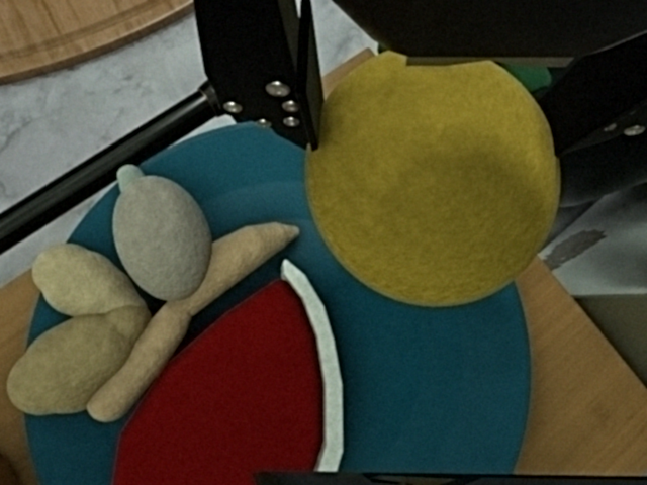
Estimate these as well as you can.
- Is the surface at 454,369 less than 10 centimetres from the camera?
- nope
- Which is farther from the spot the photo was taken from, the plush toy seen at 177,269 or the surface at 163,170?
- the surface at 163,170
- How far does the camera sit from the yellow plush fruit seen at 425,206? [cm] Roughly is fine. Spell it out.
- eleven centimetres
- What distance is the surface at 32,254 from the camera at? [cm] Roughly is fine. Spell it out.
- thirty-three centimetres
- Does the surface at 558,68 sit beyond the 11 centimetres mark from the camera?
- yep
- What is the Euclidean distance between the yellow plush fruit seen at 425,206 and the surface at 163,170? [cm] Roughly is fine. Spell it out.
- fifteen centimetres
